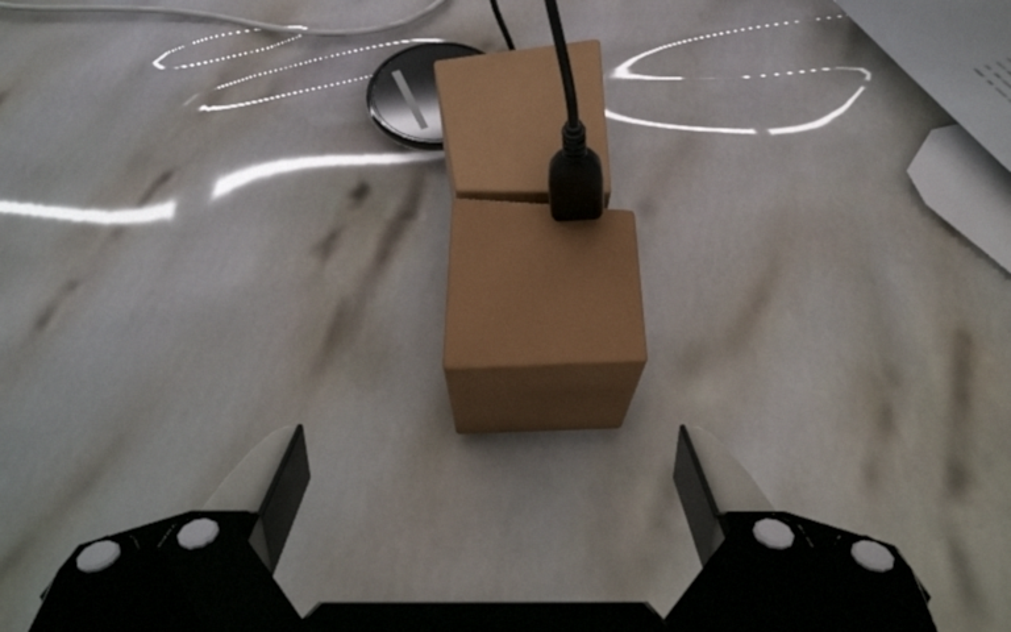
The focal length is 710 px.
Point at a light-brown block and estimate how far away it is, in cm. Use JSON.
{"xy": [560, 360], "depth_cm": 19.2}
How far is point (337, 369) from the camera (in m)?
0.251
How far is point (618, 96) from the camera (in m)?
0.314
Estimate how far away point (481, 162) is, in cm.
22.7
